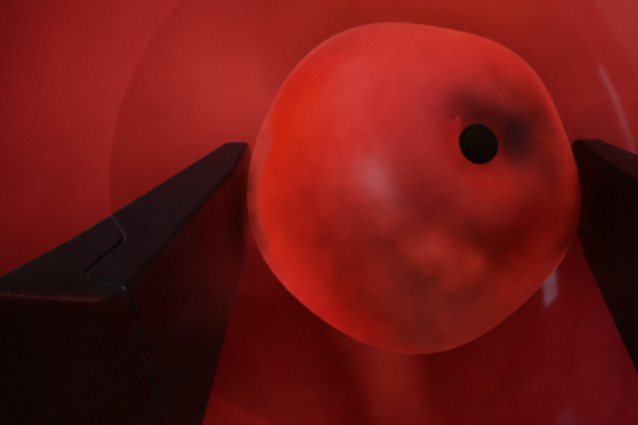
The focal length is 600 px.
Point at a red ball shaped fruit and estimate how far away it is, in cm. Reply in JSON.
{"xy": [393, 169], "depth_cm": 8.2}
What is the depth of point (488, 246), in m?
0.08
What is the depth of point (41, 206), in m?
0.11
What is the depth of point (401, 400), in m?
0.13
